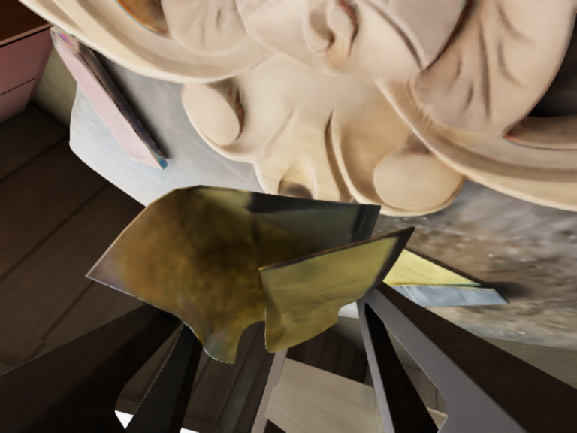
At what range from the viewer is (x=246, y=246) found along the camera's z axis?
3.72 inches

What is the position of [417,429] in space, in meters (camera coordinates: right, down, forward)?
(0.040, 0.066, 0.075)

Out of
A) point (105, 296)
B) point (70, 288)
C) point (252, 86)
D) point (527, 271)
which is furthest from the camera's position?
point (105, 296)

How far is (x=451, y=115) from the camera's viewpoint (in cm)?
8.5

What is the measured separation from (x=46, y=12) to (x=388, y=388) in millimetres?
215

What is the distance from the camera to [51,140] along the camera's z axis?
1.22 m

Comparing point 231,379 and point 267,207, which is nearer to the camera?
point 267,207

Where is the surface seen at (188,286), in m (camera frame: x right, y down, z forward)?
(-0.034, 0.024, 0.082)

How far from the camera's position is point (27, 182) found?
1138 mm

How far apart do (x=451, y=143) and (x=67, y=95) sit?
144.0 cm

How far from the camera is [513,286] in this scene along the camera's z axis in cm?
17.5

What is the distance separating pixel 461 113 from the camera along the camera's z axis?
0.276 ft

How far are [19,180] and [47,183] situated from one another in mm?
94

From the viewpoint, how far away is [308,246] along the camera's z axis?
0.308ft

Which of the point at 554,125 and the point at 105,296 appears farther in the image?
the point at 105,296

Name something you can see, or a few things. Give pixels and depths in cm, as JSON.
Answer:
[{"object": "sandpaper sheet", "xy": [444, 294], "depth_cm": 21.0}, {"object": "small pink sanding block", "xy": [89, 76], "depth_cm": 16.0}]

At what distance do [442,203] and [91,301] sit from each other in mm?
1613

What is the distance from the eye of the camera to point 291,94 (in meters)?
0.10
